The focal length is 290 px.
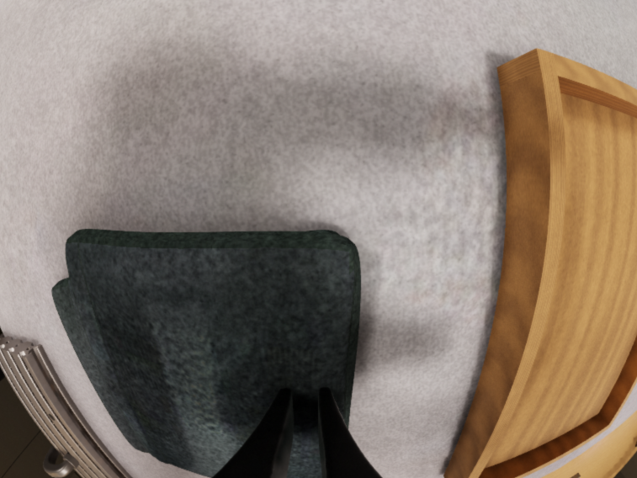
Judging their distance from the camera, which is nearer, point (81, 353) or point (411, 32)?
point (411, 32)

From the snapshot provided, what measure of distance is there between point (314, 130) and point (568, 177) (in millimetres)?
103

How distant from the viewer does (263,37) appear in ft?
0.267

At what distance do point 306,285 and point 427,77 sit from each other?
0.083 m

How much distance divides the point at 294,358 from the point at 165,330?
48mm

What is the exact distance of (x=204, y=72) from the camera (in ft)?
0.277

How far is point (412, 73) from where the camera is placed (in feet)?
0.276

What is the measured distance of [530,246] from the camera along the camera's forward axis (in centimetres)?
8.0

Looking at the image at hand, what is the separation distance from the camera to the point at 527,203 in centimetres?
8.0

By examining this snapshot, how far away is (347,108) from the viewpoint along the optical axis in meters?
0.088

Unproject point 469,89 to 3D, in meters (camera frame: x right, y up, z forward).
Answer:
(0.056, 0.055, 0.085)

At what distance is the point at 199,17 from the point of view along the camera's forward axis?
7.8 centimetres

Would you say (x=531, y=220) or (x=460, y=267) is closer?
(x=531, y=220)

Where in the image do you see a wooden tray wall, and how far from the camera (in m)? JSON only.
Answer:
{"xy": [538, 120], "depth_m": 0.066}

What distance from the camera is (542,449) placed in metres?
0.122

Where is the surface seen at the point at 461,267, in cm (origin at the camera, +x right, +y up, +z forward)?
(5.6, -1.1, 10.1)

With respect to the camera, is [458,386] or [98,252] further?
[458,386]

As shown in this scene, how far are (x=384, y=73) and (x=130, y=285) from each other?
0.116 m
